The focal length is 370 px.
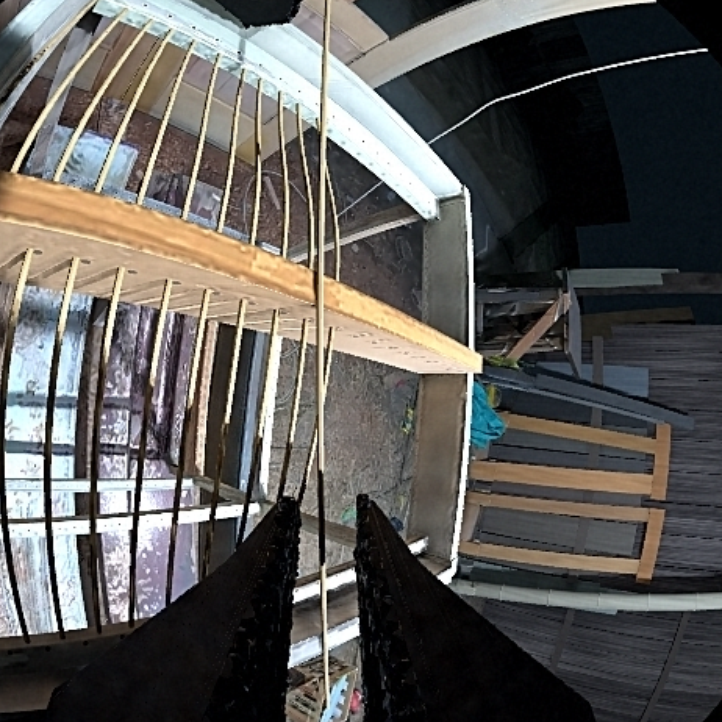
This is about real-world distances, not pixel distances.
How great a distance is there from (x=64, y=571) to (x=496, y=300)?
1871mm

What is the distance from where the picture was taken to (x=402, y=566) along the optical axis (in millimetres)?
57

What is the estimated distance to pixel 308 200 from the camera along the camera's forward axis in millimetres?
107

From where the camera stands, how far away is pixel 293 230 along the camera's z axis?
131.5 centimetres

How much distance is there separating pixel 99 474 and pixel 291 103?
399mm

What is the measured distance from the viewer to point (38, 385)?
277mm

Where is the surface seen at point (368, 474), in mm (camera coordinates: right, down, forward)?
(33, 494, 1565)

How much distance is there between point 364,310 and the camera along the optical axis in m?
0.103

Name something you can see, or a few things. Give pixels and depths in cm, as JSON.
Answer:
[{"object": "thin wooden rod", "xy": [322, 158], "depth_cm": 8.5}]

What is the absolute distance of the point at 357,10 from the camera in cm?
61.2

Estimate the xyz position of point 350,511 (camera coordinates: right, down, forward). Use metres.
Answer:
(-0.039, 0.623, 1.443)

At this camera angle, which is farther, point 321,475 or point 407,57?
point 407,57

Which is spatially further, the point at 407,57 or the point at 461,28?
the point at 407,57

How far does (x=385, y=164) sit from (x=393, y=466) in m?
1.672

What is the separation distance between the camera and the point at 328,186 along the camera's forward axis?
120mm

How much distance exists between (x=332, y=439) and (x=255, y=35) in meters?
1.372

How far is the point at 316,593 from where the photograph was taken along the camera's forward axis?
111mm

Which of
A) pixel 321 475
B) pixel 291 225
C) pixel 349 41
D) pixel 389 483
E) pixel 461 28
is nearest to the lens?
pixel 321 475
